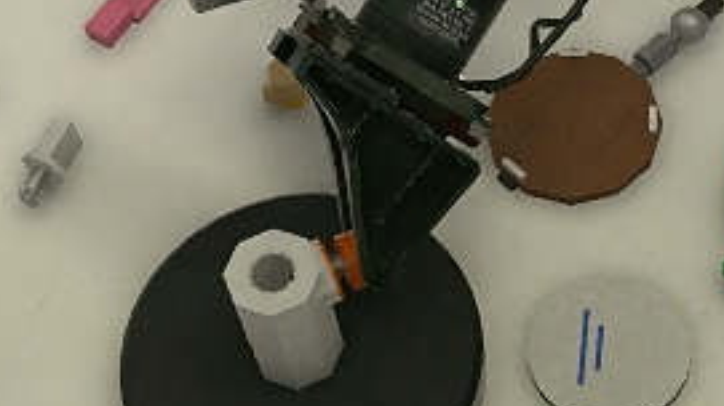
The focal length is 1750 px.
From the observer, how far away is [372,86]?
2.610 feet

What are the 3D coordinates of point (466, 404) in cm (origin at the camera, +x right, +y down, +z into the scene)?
(5.2, 10.0, 88.1)

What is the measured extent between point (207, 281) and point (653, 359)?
236 mm

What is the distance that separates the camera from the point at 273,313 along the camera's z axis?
32.48 inches

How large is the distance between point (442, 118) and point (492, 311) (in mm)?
151

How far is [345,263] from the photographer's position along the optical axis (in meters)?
0.85

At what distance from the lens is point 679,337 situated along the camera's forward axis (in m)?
0.91

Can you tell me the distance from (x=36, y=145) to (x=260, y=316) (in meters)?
0.24

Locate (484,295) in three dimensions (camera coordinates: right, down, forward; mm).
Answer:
(66, 49, 947)

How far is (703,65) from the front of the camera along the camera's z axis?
1.00 metres

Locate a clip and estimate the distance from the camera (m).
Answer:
[108,30], 1.056 m

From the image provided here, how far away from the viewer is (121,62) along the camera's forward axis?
1.06m

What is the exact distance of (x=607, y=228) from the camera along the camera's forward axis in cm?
95.9

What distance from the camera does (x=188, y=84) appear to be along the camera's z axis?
1043mm

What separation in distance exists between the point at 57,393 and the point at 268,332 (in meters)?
0.17
